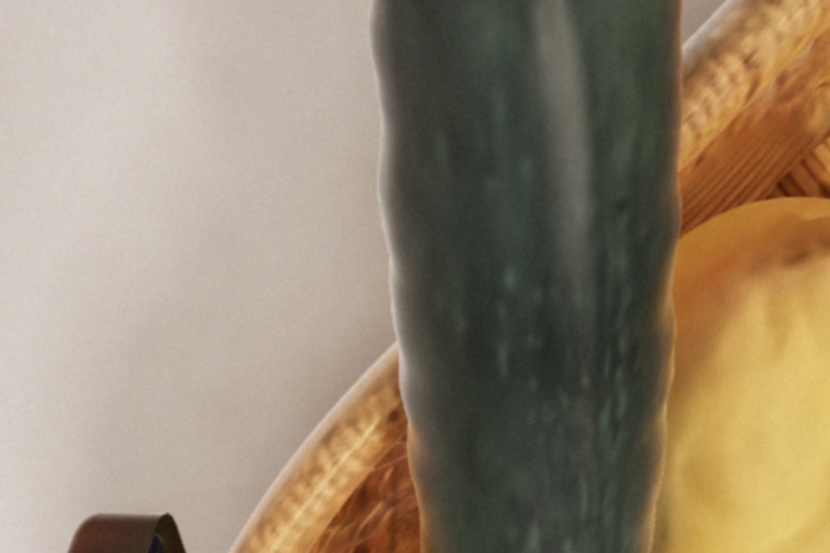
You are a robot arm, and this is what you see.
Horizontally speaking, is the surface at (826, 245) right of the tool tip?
yes
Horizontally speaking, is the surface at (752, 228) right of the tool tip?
yes
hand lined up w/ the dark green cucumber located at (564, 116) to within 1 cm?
no
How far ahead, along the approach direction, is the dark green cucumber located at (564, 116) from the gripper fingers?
3.3 cm
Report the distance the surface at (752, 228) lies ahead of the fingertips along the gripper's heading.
8.7 cm
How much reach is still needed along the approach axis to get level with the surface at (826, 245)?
7.8 cm
